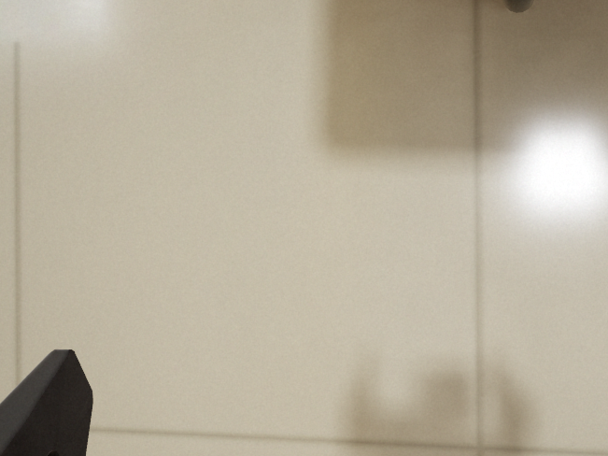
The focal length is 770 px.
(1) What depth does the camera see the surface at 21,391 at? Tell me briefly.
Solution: Close to 11.3 cm.
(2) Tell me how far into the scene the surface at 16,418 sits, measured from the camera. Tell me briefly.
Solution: Roughly 10.8 cm.
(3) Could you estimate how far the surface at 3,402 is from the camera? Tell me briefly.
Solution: Estimated at 11.1 cm.
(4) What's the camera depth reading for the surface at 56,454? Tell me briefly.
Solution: I'd estimate 11.9 cm.
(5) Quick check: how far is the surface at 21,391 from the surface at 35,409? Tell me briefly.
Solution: The distance is about 0.5 cm.
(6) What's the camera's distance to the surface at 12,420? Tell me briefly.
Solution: 10.7 cm or so.
